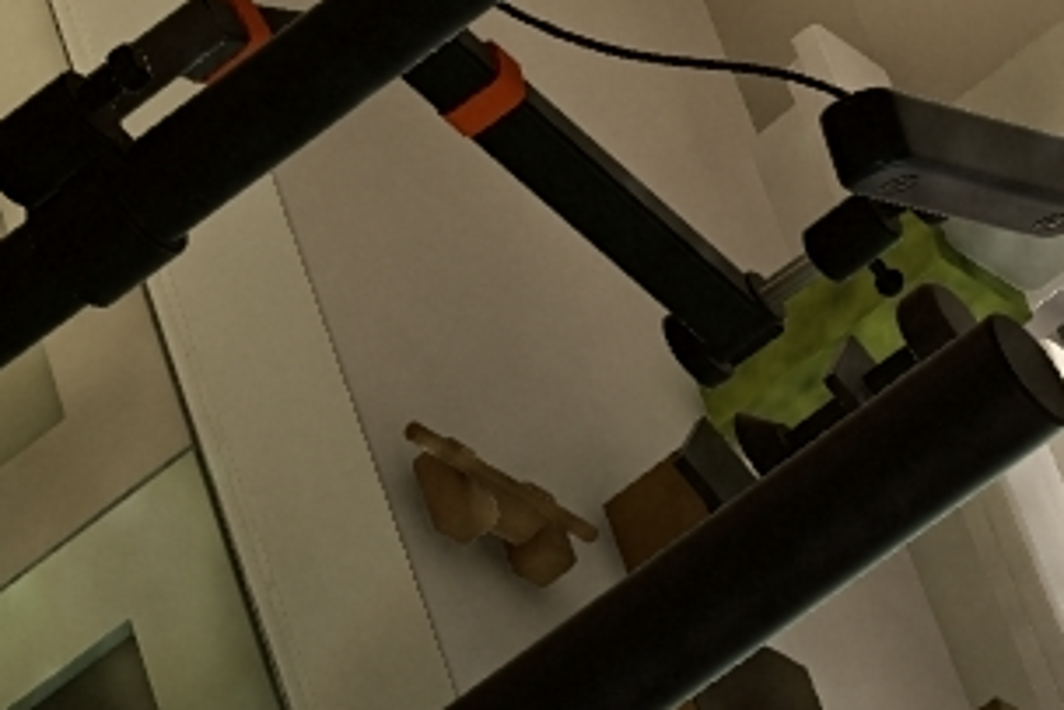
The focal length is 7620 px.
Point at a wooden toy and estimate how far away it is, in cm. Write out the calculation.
Position in the image: (526, 522)
Edge pixels: (413, 467), (577, 559)
Size in pixels = √((577 - 413)² + (559 - 467)²) = 188 px
True size ≈ 7.9 cm
Distance from the camera = focal length × true size / size in pixels = 7620 × 7.9 / 188 = 320.2 cm
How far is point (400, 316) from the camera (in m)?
3.143
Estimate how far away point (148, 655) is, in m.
3.104
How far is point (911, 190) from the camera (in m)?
2.774
